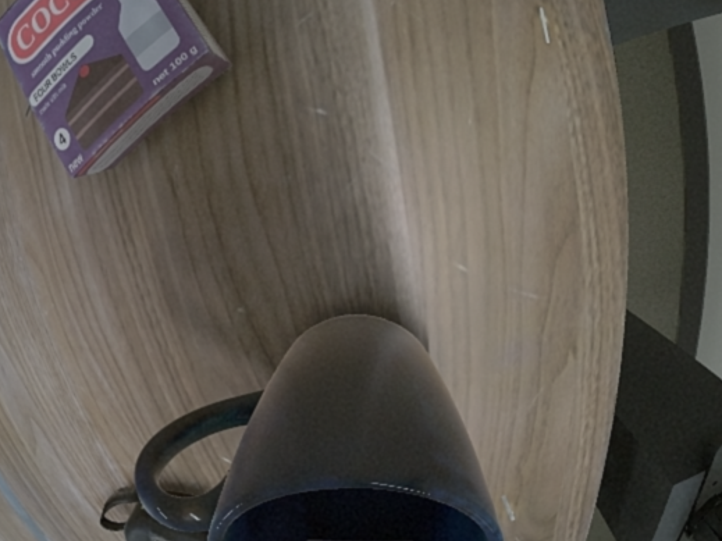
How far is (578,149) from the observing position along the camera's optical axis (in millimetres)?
164

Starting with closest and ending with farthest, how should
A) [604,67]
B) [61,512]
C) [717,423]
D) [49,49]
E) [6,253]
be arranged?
[49,49], [604,67], [6,253], [61,512], [717,423]

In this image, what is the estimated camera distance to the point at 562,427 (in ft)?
0.68

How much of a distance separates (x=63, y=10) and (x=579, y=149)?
0.23m

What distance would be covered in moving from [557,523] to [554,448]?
0.08m

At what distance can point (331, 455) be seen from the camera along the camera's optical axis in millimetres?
88

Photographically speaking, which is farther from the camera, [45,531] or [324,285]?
[45,531]

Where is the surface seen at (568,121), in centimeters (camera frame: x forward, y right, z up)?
(16.1, 9.0, 6.5)

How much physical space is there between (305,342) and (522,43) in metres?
0.15

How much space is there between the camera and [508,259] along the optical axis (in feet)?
0.59

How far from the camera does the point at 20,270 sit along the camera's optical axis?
181 mm

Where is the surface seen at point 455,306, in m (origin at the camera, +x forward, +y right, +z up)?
(0.185, 0.042, -0.016)

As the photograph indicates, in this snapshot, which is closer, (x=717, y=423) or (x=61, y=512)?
(x=61, y=512)

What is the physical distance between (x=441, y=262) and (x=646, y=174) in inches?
47.21

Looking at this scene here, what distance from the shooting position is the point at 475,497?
87mm

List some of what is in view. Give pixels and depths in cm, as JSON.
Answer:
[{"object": "purple package", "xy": [79, 28], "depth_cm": 11.8}, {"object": "dark blue cup", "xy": [411, 463], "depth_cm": 8.7}]

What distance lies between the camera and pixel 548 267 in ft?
0.59

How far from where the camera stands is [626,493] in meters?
0.30
